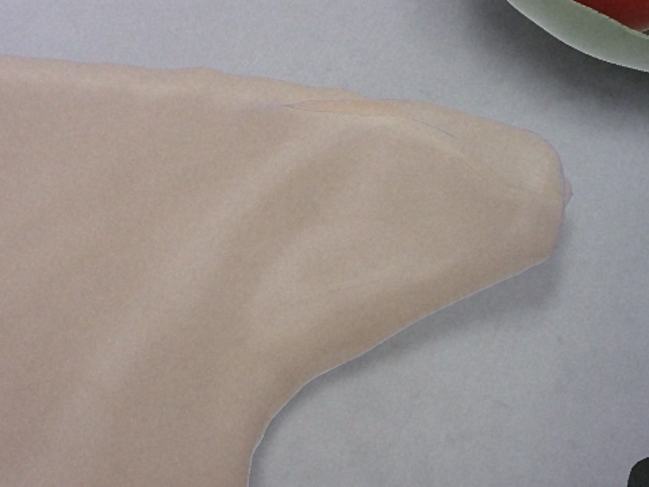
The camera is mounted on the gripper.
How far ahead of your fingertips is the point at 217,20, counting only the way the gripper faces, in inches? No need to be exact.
15 inches
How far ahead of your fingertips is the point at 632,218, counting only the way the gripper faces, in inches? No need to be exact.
11 inches
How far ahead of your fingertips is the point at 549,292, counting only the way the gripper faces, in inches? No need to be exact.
10 inches
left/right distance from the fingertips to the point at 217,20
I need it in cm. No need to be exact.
left: 2 centimeters
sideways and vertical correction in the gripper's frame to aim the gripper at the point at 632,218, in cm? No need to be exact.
right: 15 centimeters and down: 8 centimeters
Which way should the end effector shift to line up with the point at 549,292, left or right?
right
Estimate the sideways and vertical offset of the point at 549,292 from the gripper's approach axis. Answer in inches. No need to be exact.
right: 4 inches and down: 4 inches
